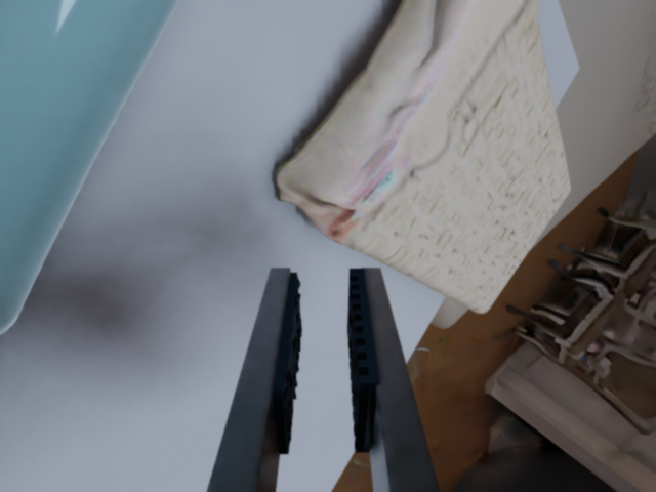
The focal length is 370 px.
Prompt: Let me check the distance from the surface at (368, 299) to the cream folded garment near (432, 188). I need it in cm.
Response: approximately 10.8 cm

Prompt: how far away is the cream folded garment near (432, 188) from the camera in this shot
I need it in cm.
Response: approximately 18.6 cm

Prompt: Quick one: depth of the surface at (65, 421) in cm?
Response: approximately 15.4 cm

Prompt: Give the depth of the surface at (368, 299) relative to the camera. I need it in cm.
Response: approximately 9.6 cm

Prompt: camera to the surface at (160, 358) distance pls
I need it in cm.
Response: approximately 16.9 cm

Prompt: Depth reading at the surface at (173, 292) in cm?
Response: approximately 15.9 cm

Prompt: What's the distance between the surface at (65, 421) and the surface at (341, 305) in cm?
Response: approximately 14.6 cm

Prompt: Checking: how far is the surface at (341, 305) from my camera right now in cm?
Response: approximately 23.4 cm

